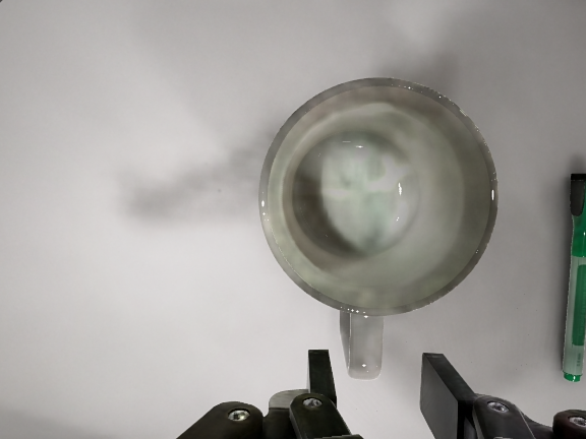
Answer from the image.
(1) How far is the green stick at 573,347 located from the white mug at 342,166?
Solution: 6.7 inches.
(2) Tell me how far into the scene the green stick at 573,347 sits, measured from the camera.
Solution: 10.3 inches.
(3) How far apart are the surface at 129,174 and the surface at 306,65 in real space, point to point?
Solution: 4.7 inches.
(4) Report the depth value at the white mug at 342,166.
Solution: 10.1 inches.
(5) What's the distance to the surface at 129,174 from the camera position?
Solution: 10.5 inches.
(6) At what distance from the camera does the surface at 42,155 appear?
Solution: 10.5 inches.
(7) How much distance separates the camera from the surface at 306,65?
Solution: 10.2 inches.
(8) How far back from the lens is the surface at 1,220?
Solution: 10.6 inches.
